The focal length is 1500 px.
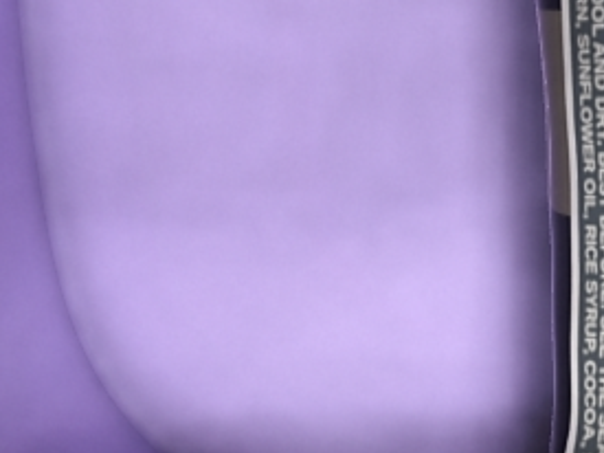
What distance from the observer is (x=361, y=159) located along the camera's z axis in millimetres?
205

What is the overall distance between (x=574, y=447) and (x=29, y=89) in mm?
87

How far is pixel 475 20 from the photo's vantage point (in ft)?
0.658

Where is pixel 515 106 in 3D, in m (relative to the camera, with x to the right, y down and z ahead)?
(0.029, -0.016, 0.203)

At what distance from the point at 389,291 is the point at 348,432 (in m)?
0.022

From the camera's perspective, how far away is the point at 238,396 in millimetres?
214

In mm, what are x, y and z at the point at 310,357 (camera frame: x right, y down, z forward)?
(1, 18, 212)

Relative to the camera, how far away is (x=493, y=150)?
20.5 cm

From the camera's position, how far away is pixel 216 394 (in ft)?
0.703

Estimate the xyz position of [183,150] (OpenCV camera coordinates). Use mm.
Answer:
(-16, -10, 205)

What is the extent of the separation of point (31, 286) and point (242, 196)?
0.031m

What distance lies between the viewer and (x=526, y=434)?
8.49 inches

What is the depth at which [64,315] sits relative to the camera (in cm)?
20.9

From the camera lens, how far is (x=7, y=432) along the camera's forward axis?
0.634ft

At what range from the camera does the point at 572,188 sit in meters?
0.190

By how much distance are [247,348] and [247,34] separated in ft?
0.146
